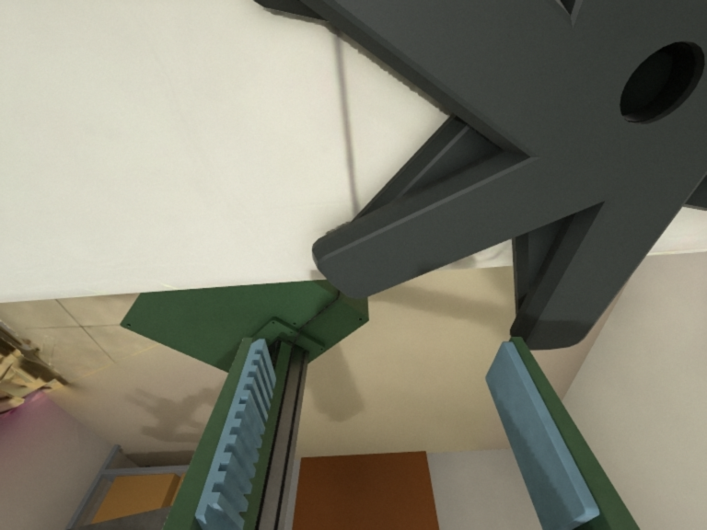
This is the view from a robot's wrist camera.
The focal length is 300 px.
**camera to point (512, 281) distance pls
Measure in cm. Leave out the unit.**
107.4

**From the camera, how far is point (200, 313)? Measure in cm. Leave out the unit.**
82.2

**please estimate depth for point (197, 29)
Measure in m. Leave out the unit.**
0.098

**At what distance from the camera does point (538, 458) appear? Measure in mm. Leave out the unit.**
81

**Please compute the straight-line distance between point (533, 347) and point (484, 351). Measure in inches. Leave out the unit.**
51.3

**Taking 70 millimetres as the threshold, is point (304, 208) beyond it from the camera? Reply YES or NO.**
YES.

